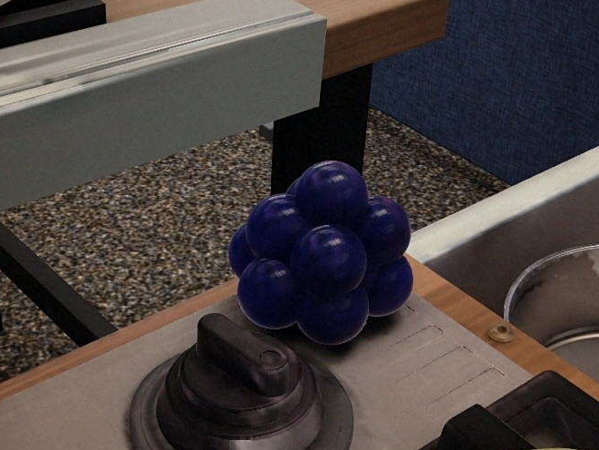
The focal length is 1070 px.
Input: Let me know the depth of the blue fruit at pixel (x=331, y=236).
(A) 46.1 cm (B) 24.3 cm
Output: B
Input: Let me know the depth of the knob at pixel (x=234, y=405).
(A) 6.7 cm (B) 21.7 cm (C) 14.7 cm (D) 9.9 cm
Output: B
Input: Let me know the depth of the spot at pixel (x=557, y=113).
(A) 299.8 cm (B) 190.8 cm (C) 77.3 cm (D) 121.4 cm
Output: D
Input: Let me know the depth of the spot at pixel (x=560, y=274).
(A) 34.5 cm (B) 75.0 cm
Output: A
